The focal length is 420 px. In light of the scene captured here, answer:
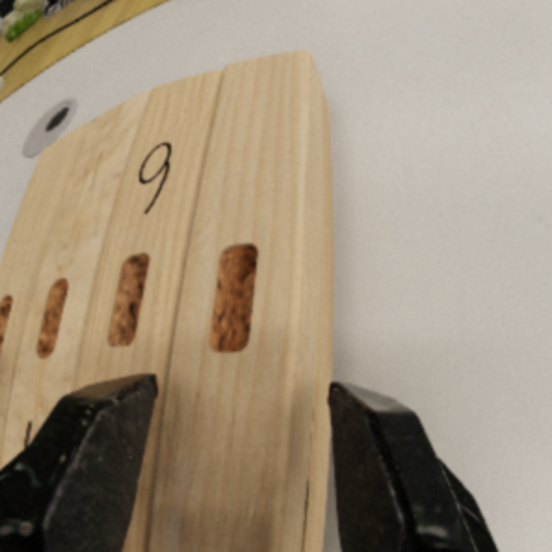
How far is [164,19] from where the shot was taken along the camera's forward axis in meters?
0.301

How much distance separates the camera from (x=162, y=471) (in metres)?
0.091

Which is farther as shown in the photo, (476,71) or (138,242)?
(476,71)

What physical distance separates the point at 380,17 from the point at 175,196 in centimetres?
16.7

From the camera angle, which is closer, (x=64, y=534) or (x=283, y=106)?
(x=64, y=534)

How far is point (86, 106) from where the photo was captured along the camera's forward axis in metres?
0.277

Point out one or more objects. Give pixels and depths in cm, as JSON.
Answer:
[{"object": "slotted wooden plank", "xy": [34, 225], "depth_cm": 15.9}]

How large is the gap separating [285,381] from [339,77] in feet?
0.518

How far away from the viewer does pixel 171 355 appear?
0.342 feet

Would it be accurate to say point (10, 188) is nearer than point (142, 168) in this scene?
No

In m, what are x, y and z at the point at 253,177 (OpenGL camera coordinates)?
(-0.006, 0.029, -0.121)

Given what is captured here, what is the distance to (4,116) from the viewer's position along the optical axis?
36.6 centimetres

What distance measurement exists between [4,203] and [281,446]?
0.952ft

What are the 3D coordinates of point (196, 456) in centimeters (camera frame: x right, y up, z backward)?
(-1.8, -4.1, -8.9)

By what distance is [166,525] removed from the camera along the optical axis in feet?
0.275

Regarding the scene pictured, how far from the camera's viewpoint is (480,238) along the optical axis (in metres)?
0.130

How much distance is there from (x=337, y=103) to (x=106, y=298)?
0.130m

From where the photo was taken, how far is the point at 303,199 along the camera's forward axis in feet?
0.367
